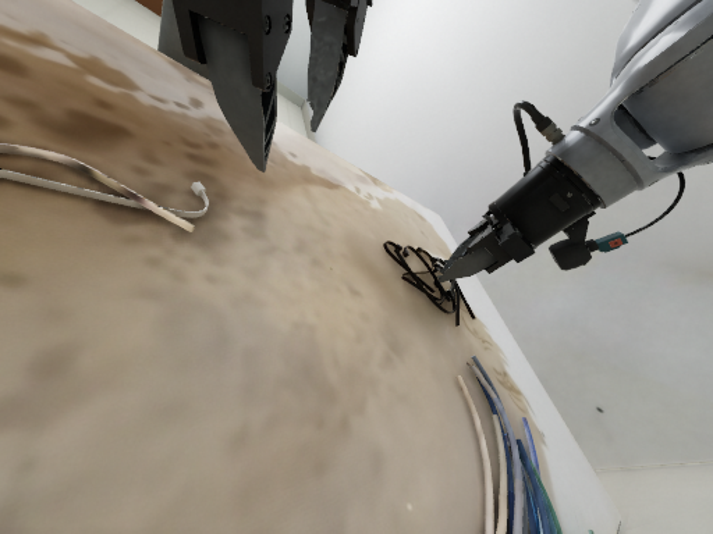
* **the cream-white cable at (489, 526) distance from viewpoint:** 187 mm.
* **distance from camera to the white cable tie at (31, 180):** 137 mm.
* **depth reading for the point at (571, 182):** 212 mm.
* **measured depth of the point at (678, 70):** 166 mm.
